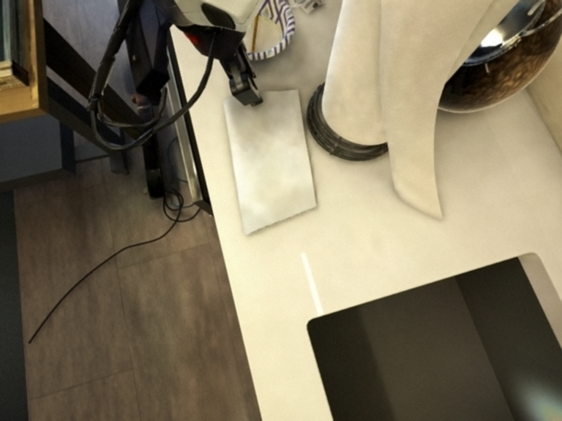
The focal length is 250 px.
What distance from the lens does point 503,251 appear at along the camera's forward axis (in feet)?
1.318

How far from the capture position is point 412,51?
20.5 centimetres

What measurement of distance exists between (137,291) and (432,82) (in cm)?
138.8

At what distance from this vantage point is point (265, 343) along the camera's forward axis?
0.375 meters

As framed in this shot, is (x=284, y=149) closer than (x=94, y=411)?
Yes

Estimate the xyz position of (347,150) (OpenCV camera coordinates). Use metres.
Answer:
(0.117, -0.104, 0.438)

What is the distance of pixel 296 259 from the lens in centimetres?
40.0

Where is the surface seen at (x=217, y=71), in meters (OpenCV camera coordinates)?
(-0.119, -0.260, 0.472)

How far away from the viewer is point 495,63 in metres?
0.331

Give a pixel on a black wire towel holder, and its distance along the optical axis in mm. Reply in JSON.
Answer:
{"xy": [313, 102], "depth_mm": 436}

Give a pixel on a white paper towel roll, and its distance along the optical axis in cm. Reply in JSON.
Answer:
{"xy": [399, 80], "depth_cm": 23.1}

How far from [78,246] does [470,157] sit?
1.604 meters

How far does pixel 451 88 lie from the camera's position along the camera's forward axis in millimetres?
369

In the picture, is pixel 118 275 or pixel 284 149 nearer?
pixel 284 149

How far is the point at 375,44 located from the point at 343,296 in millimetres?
326

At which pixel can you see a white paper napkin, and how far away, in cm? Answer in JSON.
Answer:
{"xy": [283, 181], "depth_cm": 41.6}

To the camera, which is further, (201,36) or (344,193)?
(344,193)

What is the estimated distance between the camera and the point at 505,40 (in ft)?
1.002

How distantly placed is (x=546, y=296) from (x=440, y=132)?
12.48 inches

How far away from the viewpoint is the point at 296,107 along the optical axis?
0.443 m
